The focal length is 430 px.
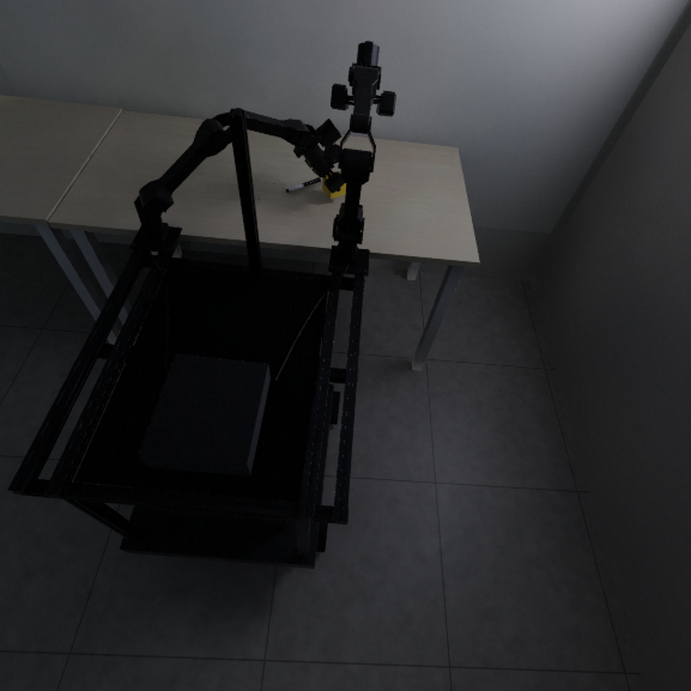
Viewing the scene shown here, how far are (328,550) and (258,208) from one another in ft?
4.089

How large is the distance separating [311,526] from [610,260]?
5.134ft

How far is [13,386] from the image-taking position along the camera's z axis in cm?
186.2

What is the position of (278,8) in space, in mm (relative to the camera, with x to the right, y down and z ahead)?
(-225, -1143, 1461)

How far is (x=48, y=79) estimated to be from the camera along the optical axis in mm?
1693

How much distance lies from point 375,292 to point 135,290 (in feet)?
4.018

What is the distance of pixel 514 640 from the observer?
147.0 centimetres

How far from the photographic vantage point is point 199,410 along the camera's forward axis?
991mm

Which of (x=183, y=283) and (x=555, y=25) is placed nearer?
(x=183, y=283)

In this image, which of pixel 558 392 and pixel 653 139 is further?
pixel 558 392

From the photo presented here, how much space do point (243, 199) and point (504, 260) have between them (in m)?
1.680

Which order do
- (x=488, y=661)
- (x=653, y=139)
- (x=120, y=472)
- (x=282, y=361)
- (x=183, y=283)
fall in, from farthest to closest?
(x=653, y=139), (x=488, y=661), (x=183, y=283), (x=282, y=361), (x=120, y=472)

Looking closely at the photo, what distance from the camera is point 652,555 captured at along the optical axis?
4.676 feet

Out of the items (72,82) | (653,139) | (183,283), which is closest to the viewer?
(183,283)

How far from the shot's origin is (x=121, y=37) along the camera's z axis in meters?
1.559

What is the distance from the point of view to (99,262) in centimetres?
156.2

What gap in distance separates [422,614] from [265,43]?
6.851 ft

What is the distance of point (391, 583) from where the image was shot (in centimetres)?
154.1

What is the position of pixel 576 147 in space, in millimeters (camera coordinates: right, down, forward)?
(983, -840, 1801)

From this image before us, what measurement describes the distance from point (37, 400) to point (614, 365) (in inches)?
92.67

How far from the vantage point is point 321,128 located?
1.306 meters

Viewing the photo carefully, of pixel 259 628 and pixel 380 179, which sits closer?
pixel 259 628

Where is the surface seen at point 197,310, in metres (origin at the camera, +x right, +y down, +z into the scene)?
(-0.420, -0.100, 1.237)
